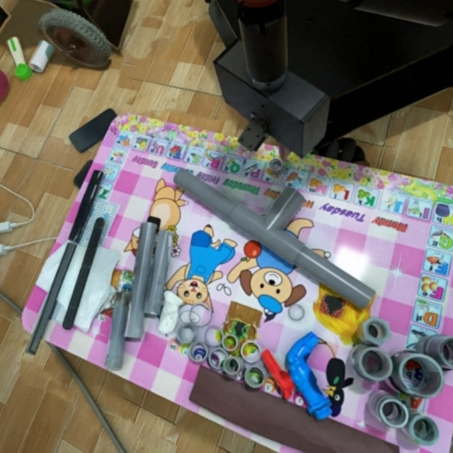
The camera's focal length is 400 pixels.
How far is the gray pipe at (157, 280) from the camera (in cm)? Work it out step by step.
Real size ≈ 13.6 cm
Edges: (151, 313), (167, 230)
Size in the image = √((167 − 151)² + (313 − 230)²) = 85 px
Depth = focal length × real size ÷ size in the image = 400 × 13.6 ÷ 85 = 64.0 cm
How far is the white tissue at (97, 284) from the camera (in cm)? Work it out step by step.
Real size ≈ 14.1 cm
Edges: (83, 331), (109, 249)
Size in the image = √((109 − 83)² + (331 − 249)²) = 86 px
Depth = focal length × real size ÷ size in the image = 400 × 14.1 ÷ 86 = 65.6 cm
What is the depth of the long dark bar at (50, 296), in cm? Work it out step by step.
Real size ≈ 19.4 cm
Edges: (29, 353), (72, 243)
Size in the image = √((72 − 29)² + (353 − 243)²) = 118 px
Depth = focal length × real size ÷ size in the image = 400 × 19.4 ÷ 118 = 65.8 cm
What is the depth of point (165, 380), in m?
0.61
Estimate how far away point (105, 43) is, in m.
1.19
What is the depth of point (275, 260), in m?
0.64
